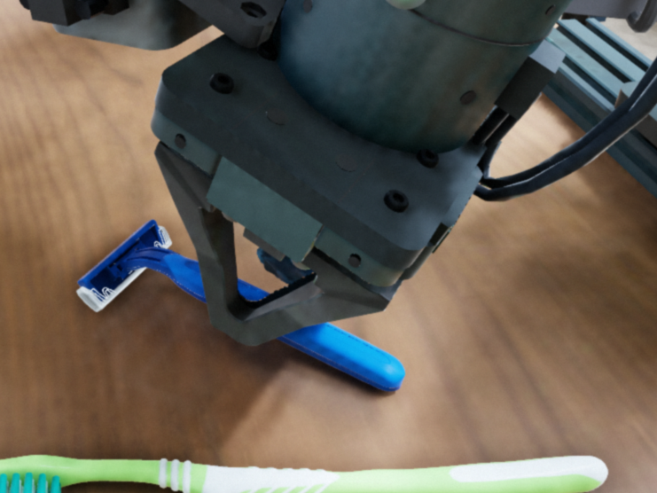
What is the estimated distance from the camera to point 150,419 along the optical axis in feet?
0.781

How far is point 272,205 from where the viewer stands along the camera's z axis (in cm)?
16.3

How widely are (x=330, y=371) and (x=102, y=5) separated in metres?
0.134

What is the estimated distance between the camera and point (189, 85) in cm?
16.1

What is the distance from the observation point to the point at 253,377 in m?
0.254

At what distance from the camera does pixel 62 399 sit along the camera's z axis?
24.1 centimetres

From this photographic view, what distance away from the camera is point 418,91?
0.163 meters

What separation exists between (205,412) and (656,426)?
146mm

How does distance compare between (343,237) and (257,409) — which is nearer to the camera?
(343,237)

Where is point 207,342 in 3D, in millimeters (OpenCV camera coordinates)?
(-41, 33, 264)

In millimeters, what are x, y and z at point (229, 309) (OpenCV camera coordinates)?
(-30, 19, 237)

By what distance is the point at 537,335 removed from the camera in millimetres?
281

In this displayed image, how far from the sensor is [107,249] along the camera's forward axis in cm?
29.7

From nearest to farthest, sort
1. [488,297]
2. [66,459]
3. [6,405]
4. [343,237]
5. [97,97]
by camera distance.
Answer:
1. [343,237]
2. [66,459]
3. [6,405]
4. [488,297]
5. [97,97]

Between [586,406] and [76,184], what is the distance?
21.9cm

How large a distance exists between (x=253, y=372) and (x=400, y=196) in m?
0.114
